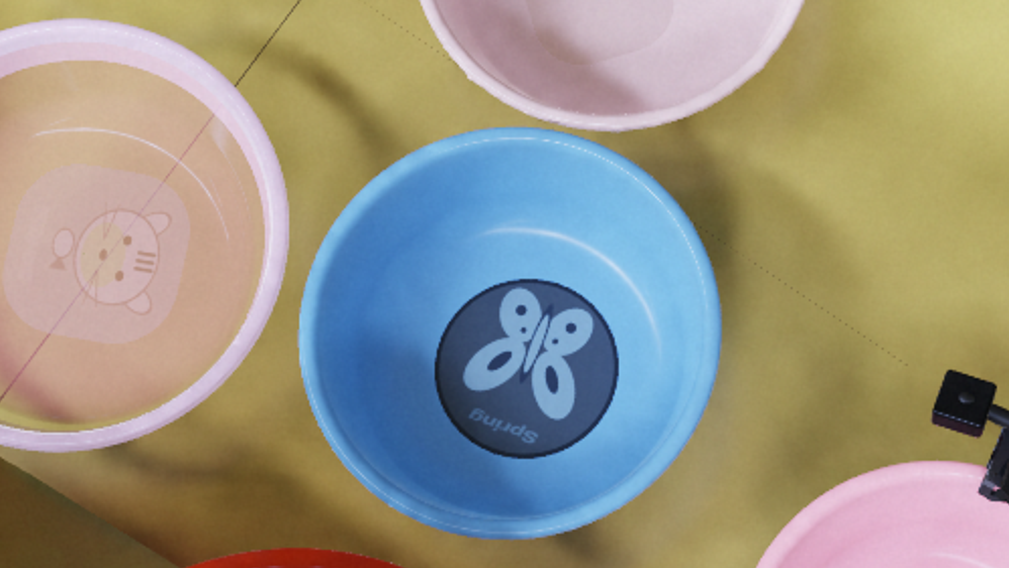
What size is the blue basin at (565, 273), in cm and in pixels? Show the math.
Actual size ≈ 35.1 cm
Edge pixels: (299, 333), (721, 333)
Size in the image = 721 - 299 = 422 px
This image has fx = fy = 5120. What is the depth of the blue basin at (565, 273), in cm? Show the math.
Depth = focal length · actual size / size in the image = 5120 · 35.1 / 422 = 425.9 cm
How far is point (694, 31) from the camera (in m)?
4.461
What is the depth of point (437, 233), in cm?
439.4
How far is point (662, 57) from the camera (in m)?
4.455
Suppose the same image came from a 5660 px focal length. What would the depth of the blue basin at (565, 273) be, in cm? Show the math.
Depth = focal length · actual size / size in the image = 5660 · 35.1 / 422 = 470.8 cm
